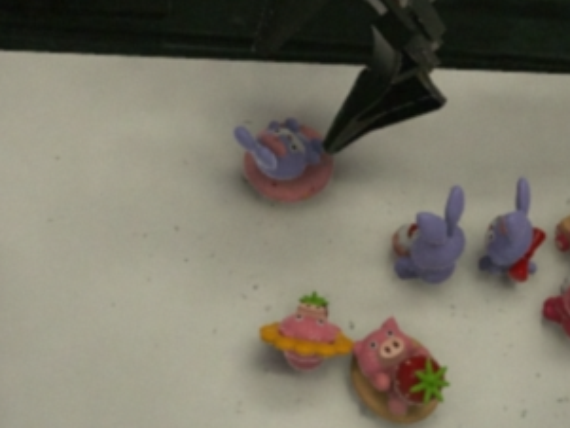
**Question:** Estimate the camera's range to the pink animal toy at (385, 375). I need it in mm. Write numbers in words.
**Answer:** Six hundred thirty-five millimetres

**Question:** Estimate, in the real 3D scene, the distance from the pink animal toy at (385, 375) to pixel (472, 105). I need it in mm. Write numbers in words.
**Answer:** Two hundred forty-four millimetres

**Question:** What depth would a depth sensor at the camera report for the purple rabbit toy at (277, 167) (mm)? Write numbers in words.
**Answer:** Six hundred ninety-three millimetres

**Question:** Is pixel (377, 118) at less than 930 millimetres from the camera?
**Answer:** Yes

